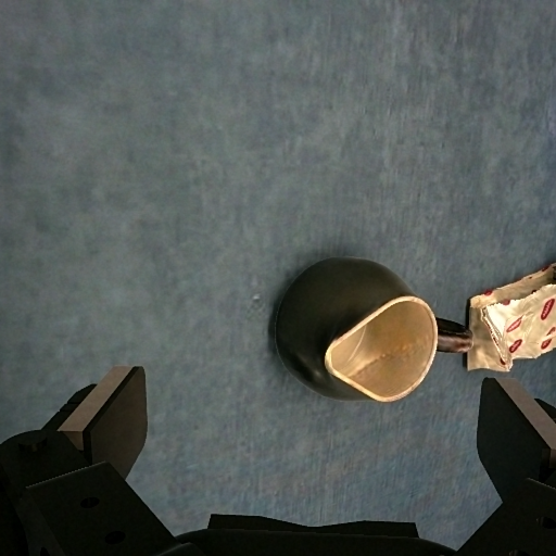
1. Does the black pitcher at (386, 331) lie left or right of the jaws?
My answer: right.
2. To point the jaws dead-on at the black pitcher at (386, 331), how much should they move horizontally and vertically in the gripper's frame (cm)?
To line the gripper up with the black pitcher at (386, 331) in its own frame, it should move 5.2 centimetres to the right and 5.7 centimetres down.
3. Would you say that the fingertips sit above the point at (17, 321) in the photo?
Nope.
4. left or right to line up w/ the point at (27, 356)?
The answer is left.
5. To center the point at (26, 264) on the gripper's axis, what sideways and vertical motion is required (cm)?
The alignment correction needed for the point at (26, 264) in the tool frame is 13.4 centimetres to the left and 1.0 centimetres up.
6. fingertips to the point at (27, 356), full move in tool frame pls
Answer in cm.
Measured from the fingertips in the gripper frame, the point at (27, 356) lies 13.8 centimetres to the left, 3.6 centimetres down and 11.6 centimetres forward.
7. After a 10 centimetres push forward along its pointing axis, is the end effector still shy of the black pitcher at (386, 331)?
yep
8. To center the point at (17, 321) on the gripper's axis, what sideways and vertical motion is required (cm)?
In the gripper's own frame, pointing the fingers straight at the point at (17, 321) calls for a shift of 14.0 centimetres to the left and 1.8 centimetres down.
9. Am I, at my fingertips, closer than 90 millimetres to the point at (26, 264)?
nope
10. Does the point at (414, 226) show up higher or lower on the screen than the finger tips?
The point at (414, 226) is higher in the photo.
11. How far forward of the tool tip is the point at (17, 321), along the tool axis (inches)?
Still 4.5 inches.
